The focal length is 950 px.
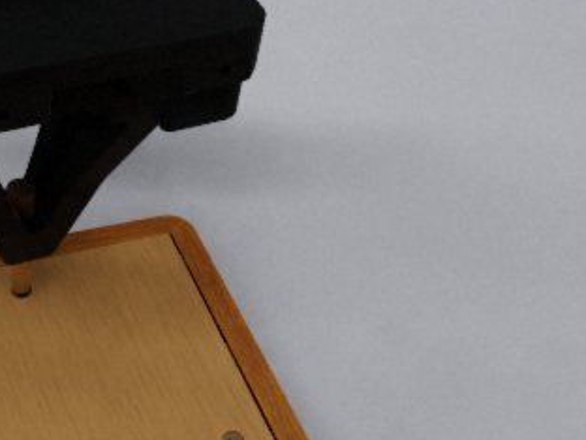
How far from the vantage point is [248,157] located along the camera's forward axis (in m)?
0.37

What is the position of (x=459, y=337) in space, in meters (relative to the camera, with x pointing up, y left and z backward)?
(-0.040, -0.056, -0.330)

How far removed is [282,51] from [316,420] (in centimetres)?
19.6

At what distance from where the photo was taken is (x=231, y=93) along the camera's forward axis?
0.20 metres

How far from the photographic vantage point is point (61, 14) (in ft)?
0.56

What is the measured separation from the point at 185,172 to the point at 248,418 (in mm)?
126

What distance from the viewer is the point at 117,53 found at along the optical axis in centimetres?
16.7

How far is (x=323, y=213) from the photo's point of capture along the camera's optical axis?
1.181 feet

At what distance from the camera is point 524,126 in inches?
16.81

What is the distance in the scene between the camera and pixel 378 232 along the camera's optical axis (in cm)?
35.9

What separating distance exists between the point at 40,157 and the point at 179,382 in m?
0.07

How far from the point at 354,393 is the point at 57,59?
175 mm

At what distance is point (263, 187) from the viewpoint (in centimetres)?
36.3

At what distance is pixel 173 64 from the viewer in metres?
0.18

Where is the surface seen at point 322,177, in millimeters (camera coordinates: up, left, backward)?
(17, -11, -374)

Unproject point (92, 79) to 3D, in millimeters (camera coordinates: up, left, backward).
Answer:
(25, 36, -168)
